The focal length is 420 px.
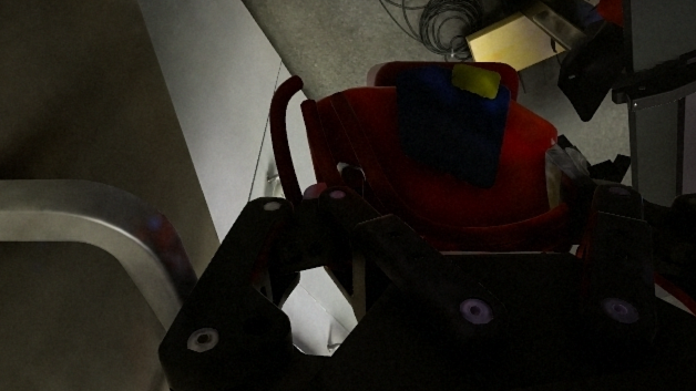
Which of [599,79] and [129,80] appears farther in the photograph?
[599,79]

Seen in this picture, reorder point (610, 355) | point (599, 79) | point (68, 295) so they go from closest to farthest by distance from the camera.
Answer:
point (610, 355)
point (68, 295)
point (599, 79)

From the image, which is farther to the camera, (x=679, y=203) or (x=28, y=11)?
(x=679, y=203)

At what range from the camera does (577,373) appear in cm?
7.0

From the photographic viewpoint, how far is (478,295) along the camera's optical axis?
0.256 feet

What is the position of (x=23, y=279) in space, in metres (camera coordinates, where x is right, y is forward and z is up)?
(-0.066, 0.085, -0.017)

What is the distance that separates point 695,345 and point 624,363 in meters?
0.01

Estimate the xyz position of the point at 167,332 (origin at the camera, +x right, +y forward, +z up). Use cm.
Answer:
(-3.3, 7.8, -2.6)

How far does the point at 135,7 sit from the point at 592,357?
0.518ft

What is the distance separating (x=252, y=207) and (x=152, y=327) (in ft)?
0.19

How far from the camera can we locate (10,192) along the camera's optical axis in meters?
0.07

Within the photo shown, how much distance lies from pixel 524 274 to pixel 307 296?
2.069ft

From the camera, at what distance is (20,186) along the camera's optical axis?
7.4cm

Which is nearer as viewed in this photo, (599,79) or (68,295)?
(68,295)

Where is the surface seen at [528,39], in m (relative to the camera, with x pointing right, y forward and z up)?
(0.461, 1.066, 0.399)

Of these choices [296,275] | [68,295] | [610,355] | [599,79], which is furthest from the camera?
[599,79]

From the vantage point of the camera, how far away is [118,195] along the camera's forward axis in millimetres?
77

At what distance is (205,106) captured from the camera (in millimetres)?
652

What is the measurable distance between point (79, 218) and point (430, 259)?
0.07 m

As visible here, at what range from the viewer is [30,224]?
0.236 feet

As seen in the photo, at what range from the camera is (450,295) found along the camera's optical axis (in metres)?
0.08

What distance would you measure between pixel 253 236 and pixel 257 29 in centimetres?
102.0

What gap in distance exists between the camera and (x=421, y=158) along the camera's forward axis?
128mm
